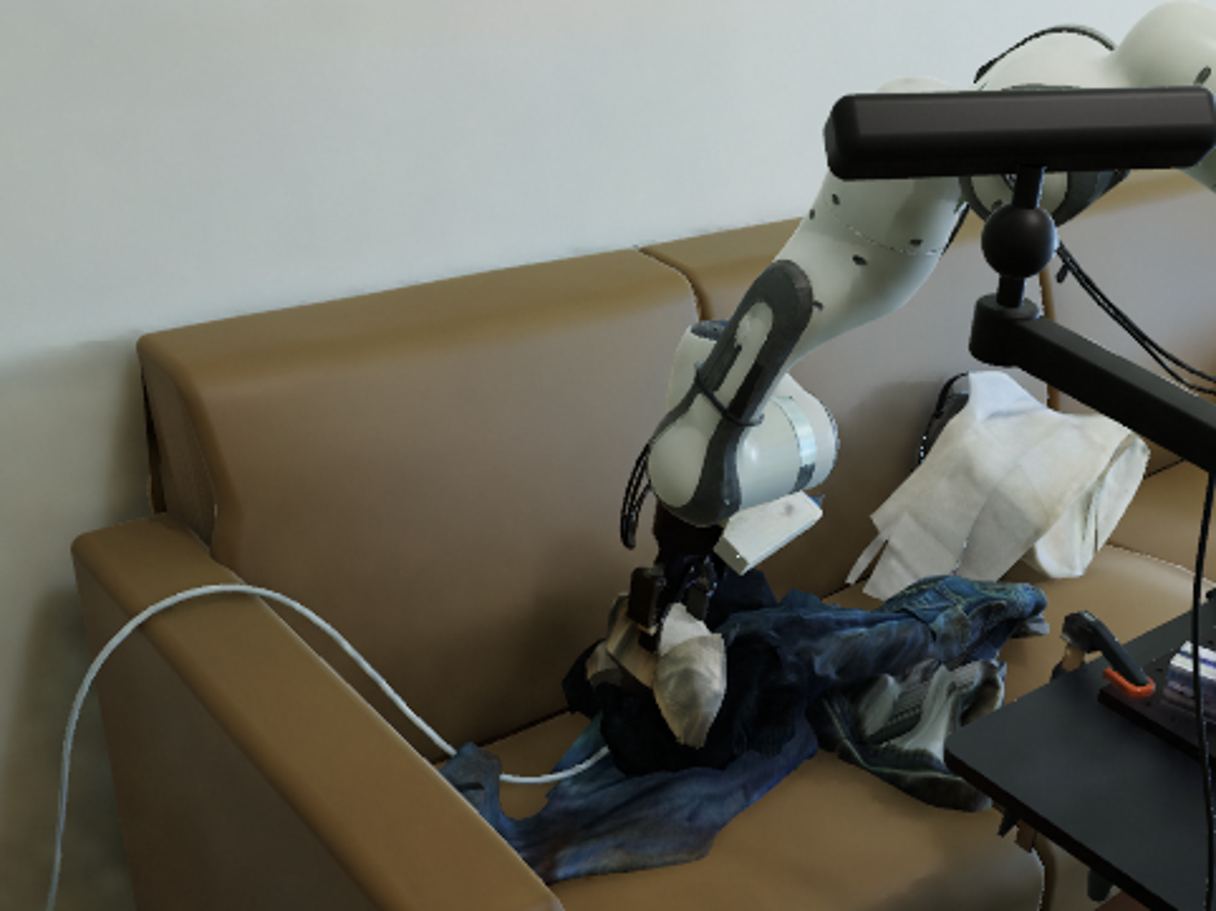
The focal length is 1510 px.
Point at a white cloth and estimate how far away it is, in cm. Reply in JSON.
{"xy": [1017, 475], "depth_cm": 186.4}
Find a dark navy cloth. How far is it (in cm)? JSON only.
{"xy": [745, 705], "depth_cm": 152.4}
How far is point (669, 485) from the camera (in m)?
1.287
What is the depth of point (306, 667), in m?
1.282
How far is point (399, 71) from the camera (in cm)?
154.3
